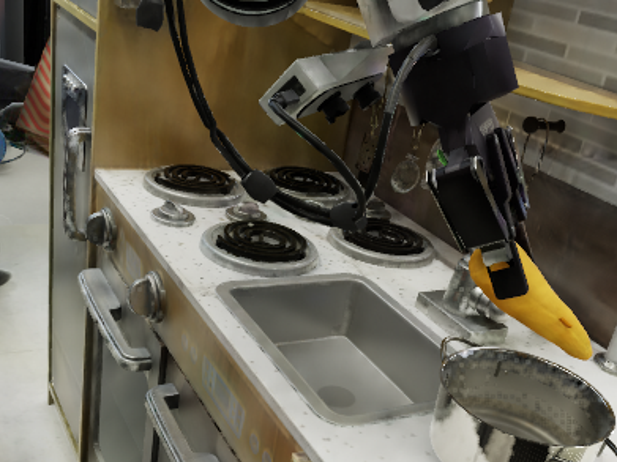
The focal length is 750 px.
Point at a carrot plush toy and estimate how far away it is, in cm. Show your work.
Pixel: (543, 303)
Edges: (514, 318), (551, 288)
Size in the image = sqrt((551 - 514)^2 + (318 - 288)^2) = 48 px
Actual size ≈ 3.2 cm
Distance = focal length * actual size / size in the image = 750 * 3.2 / 48 = 50.0 cm
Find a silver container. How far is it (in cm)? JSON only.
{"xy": [515, 442], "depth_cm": 50.1}
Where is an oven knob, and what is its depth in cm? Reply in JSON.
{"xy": [138, 290], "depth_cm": 81.3}
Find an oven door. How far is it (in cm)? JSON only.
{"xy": [114, 424], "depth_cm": 108.5}
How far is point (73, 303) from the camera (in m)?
1.214
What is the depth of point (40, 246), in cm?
207.6
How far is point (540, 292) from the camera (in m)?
0.505
